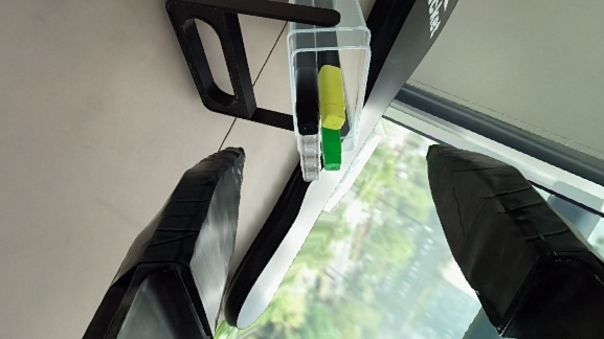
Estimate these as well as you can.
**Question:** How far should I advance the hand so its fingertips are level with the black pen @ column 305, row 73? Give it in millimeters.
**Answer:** 50 millimeters

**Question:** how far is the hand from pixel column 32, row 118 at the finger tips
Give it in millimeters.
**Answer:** 142 millimeters

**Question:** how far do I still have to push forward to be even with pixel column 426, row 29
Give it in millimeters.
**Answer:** 360 millimeters

